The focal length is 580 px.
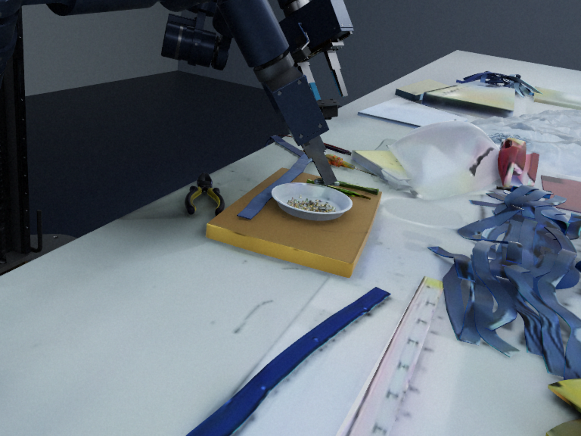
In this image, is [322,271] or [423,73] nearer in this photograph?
[322,271]

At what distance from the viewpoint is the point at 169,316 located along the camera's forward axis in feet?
1.815

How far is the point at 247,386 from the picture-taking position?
47.1cm

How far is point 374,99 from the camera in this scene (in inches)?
69.31

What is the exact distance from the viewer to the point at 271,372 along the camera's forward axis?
1.613 ft

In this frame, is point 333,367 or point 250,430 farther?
point 333,367

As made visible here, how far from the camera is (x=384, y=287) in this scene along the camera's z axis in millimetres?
671

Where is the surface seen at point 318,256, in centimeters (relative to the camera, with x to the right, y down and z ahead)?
(3.2, 4.5, 67.9)

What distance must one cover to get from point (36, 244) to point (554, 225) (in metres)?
1.155

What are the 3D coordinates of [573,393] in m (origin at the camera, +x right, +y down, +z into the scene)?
(0.248, 0.154, 0.516)

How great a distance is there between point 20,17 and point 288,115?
2.250 ft

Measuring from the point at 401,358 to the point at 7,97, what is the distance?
0.953 m

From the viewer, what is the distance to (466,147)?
3.504 feet

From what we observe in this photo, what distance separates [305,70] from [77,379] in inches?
29.73

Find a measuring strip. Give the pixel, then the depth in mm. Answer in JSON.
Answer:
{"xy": [387, 379], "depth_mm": 511}

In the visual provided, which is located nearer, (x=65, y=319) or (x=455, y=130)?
(x=65, y=319)

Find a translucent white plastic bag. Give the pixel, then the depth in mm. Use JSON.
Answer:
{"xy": [461, 162], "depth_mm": 1039}

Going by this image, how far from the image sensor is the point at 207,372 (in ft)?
1.595

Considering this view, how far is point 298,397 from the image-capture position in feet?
1.559

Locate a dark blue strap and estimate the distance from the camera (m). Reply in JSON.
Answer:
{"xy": [238, 406], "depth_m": 0.448}
